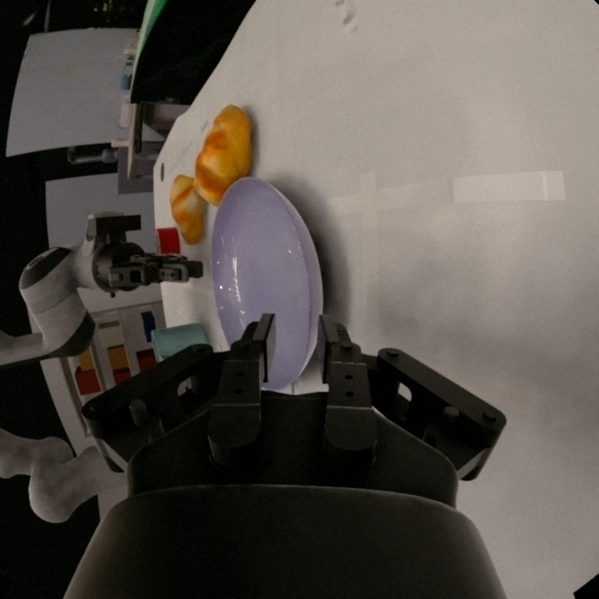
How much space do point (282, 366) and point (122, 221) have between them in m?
0.326

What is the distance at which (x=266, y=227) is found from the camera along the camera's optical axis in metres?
0.265

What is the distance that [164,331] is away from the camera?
0.469m

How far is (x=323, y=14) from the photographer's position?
153mm

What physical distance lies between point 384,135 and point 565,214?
109 mm

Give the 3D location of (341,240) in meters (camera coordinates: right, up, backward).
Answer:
(0.029, 0.040, -0.194)

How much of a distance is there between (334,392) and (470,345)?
0.091 m

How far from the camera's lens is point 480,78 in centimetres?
9.1

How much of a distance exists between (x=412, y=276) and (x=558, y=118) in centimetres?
11.3

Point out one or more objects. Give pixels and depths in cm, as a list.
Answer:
- orange striped bread (211, 173): 26.4 cm

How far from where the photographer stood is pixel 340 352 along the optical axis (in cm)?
11.2

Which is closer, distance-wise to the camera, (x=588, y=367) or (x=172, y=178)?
(x=588, y=367)

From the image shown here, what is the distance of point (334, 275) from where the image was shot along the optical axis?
0.206 meters

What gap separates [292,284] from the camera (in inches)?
9.59

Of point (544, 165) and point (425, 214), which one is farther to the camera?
point (425, 214)

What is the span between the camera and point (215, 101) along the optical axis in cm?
34.4

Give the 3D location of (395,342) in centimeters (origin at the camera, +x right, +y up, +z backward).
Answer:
(5.8, -2.6, -16.9)
